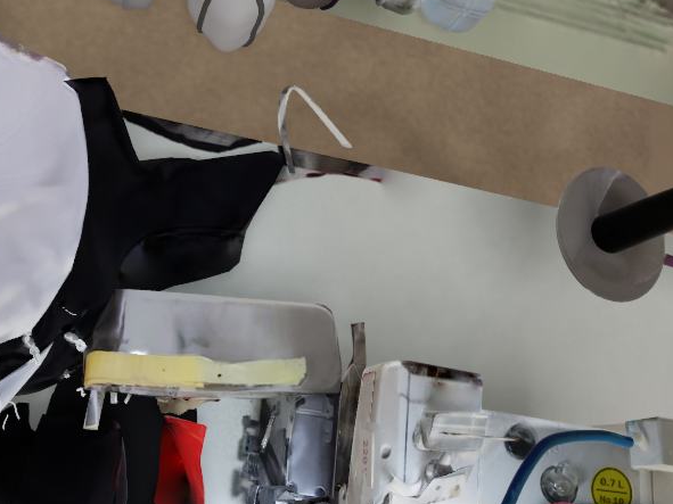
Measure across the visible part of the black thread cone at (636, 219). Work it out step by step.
Physical size ≈ 3.6 cm
Endpoints: (630, 203), (645, 242)
Apparent size = √((645 - 630)² + (242 - 203)²) = 42 px
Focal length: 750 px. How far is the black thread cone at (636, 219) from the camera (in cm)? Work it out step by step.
Distance from the camera = focal length × physical size / apparent size = 750 × 3.6 / 42 = 64.3 cm
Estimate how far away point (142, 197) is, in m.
0.707
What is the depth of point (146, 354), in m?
0.630
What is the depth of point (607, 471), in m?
0.541
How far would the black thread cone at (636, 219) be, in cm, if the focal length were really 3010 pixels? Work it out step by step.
Distance from the camera = focal length × physical size / apparent size = 3010 × 3.6 / 42 = 258.0 cm
